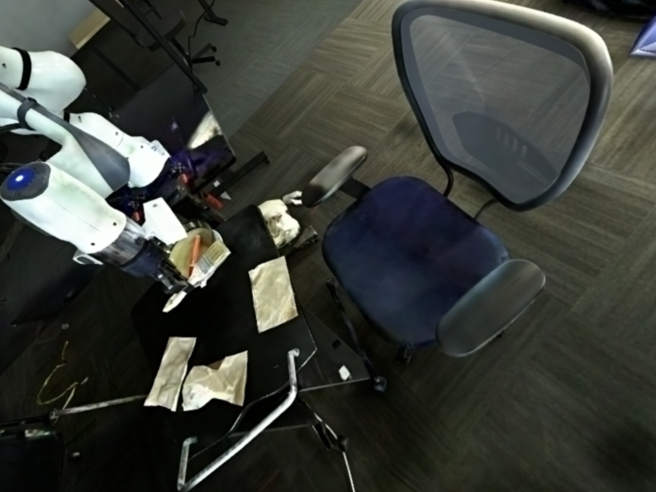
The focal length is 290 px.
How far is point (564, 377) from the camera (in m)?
0.98
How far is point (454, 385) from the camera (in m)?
1.09
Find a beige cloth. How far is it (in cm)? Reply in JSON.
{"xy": [221, 373], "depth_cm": 66.6}
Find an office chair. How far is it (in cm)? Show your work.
Pixel: (496, 98)
Edges: (386, 342), (507, 3)
Span in pixels = sqrt((507 - 386)^2 + (342 - 3)^2) = 360 px
Real span ≈ 76.8 cm
Distance = focal length * real span / span in pixels = 290 * 76.8 / 360 = 61.9 cm
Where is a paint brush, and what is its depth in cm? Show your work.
Pixel: (208, 264)
Edges: (192, 284), (223, 244)
Span in pixels = sqrt((223 - 192)^2 + (284 - 244)^2) = 51 px
Real span ≈ 11.7 cm
Distance = focal length * real span / span in pixels = 290 * 11.7 / 51 = 66.5 cm
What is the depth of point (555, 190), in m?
0.56
